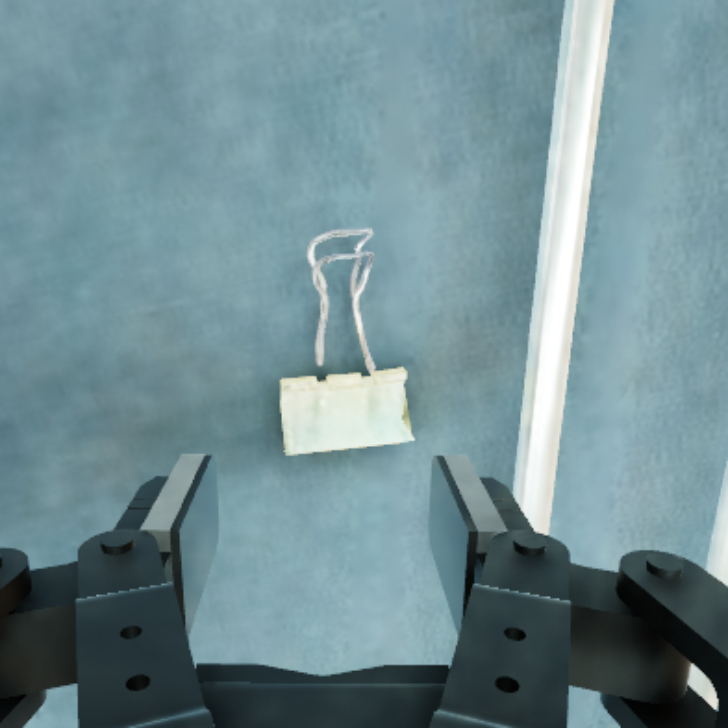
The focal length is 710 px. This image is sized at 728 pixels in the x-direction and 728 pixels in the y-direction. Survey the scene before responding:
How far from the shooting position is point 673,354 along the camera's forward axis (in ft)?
0.687

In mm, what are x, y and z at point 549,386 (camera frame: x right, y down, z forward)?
(43, 5, 168)

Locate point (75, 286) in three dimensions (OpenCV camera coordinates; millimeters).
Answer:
(-71, -19, 172)

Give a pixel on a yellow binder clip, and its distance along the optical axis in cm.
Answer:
[349, 425], 18.4 cm

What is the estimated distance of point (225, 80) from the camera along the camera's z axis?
0.551 ft

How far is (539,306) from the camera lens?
16.5cm

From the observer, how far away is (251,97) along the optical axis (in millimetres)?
170

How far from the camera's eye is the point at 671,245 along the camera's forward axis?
0.659ft

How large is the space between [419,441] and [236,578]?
6.6 centimetres

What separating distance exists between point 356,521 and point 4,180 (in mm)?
127

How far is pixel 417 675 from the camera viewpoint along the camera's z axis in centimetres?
8.4

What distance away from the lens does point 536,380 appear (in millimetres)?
169

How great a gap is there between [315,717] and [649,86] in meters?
0.175

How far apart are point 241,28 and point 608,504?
0.543ft

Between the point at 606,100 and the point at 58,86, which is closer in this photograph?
the point at 58,86

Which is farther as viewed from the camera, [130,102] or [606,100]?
[606,100]

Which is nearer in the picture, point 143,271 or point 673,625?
point 673,625

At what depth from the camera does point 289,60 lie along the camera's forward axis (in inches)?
6.69
